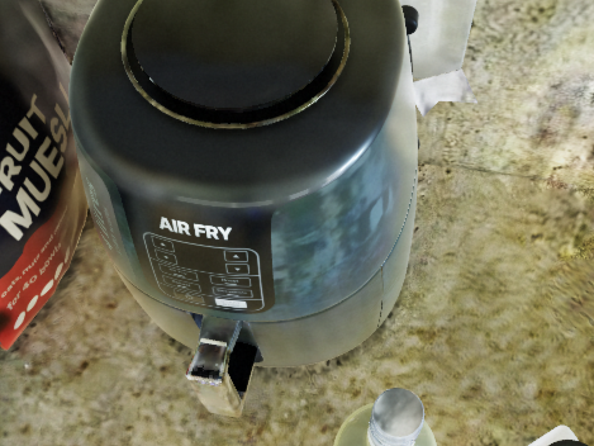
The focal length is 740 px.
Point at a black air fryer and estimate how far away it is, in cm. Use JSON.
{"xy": [237, 133], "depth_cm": 47.5}
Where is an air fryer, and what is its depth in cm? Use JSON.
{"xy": [314, 342], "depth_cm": 64.9}
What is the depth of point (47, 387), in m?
0.72
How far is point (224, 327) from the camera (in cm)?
58.7
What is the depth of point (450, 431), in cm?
71.6
